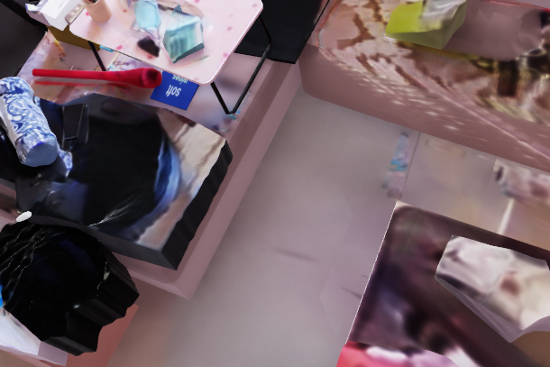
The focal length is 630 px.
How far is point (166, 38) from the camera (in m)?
2.130
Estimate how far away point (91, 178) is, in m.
2.022
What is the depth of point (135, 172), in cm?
205.4
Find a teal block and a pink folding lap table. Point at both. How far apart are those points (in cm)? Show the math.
Teal block: pixel (179, 42), depth ≈ 211.4 cm
Pink folding lap table: pixel (226, 8), depth ≈ 221.0 cm
Difference in the image plane ≈ 19.4 cm
Depth difference = 221.0 - 211.4 = 9.6 cm
Distance = √(difference in the image plane² + depth difference²) = √(19.4² + 9.6²) = 21.6 cm
